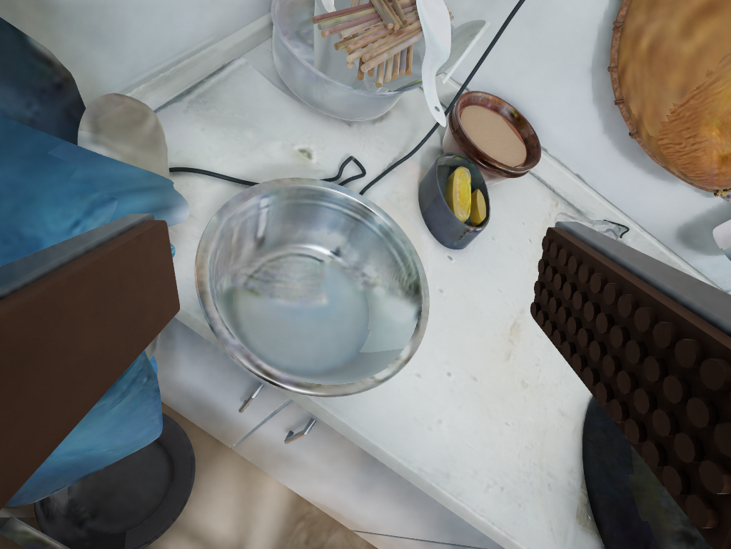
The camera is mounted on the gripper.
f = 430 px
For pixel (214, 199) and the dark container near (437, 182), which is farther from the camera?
dark container near (437, 182)
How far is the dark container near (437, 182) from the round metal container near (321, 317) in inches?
10.1
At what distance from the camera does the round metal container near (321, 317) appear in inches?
19.9
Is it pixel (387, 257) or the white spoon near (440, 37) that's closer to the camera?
pixel (387, 257)
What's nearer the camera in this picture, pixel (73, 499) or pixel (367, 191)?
pixel (367, 191)
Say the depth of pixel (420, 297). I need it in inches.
18.7
